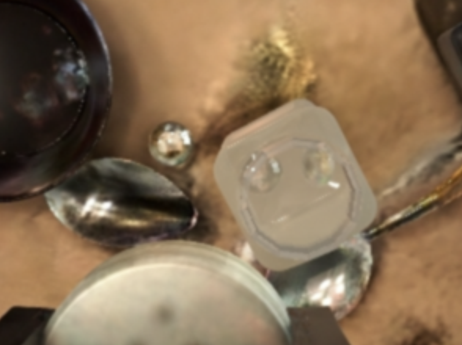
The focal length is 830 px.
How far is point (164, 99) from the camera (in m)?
0.337
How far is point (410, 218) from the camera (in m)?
0.331
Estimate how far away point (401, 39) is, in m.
0.331
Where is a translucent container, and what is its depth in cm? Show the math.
Location: (300, 195)
Endpoints: (234, 215), (353, 154)
Apparent size = sqrt((353 - 234)^2 + (215 - 154)^2) = 134 px
Actual size ≈ 4.1 cm
Depth = focal length * actual size / apparent size = 830 * 4.1 / 134 = 25.4 cm
